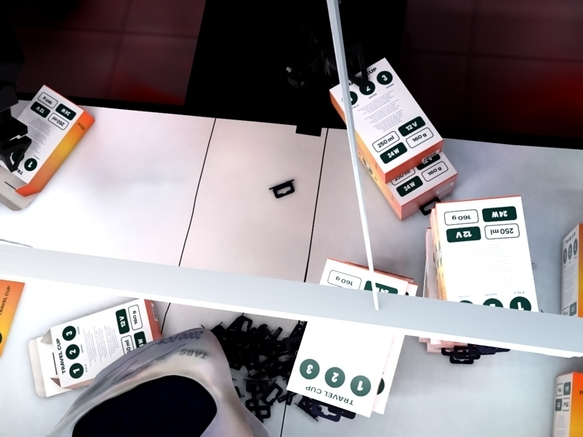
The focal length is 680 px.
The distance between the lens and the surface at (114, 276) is 0.60m.
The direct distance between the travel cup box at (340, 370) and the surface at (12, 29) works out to 0.85m.
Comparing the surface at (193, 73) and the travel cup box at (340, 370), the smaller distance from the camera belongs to the travel cup box at (340, 370).
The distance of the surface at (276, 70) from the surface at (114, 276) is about 1.46m.
